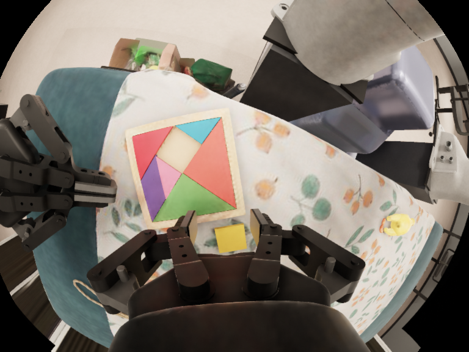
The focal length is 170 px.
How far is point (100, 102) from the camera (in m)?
0.16
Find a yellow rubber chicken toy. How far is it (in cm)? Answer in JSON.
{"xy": [402, 228], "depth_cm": 21.6}
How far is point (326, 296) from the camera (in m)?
0.05
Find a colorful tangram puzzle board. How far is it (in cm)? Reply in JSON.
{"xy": [175, 146], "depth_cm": 18.0}
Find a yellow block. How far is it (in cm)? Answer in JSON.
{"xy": [228, 239], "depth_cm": 20.2}
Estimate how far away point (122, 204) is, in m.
0.18
